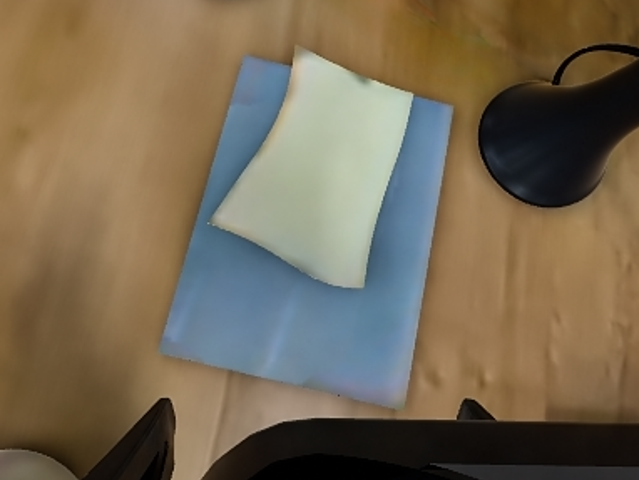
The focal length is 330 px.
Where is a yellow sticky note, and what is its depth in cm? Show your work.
Pixel: (362, 119)
Endpoints: (283, 258), (360, 75)
Apparent size = √((360 - 283)² + (258 - 75)²) = 199 px
Actual size ≈ 14.2 cm
Depth = focal length · actual size / apparent size = 330 · 14.2 / 199 = 23.5 cm
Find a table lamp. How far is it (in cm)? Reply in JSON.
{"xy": [522, 141], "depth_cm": 23.3}
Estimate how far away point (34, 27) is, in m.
0.258
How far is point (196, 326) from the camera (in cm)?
22.0
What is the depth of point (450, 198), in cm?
25.0
